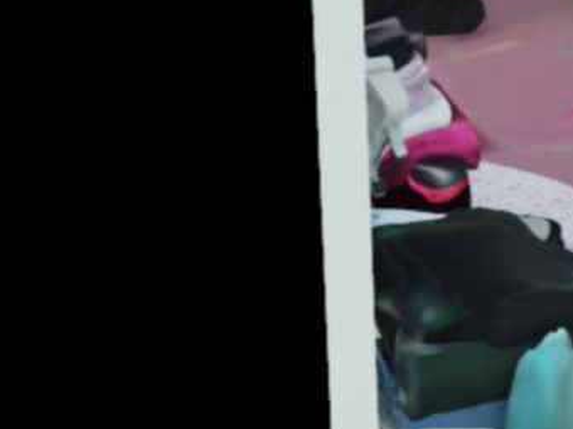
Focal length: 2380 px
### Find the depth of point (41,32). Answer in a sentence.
Point (41,32) lies at roughly 2.16 m from the camera.

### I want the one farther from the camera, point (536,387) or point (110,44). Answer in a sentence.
Ranking point (536,387) and point (110,44) by depth, the farther comes out as point (536,387).

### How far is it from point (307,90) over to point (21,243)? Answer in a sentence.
Point (307,90) and point (21,243) sit about 0.30 m from each other.

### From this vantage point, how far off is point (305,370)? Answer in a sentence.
The depth of point (305,370) is 2.32 m.

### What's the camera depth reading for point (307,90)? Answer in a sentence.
In this image, the depth of point (307,90) is roughly 2.23 m.

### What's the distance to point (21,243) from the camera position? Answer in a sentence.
The distance between the lens and point (21,243) is 2.22 m.

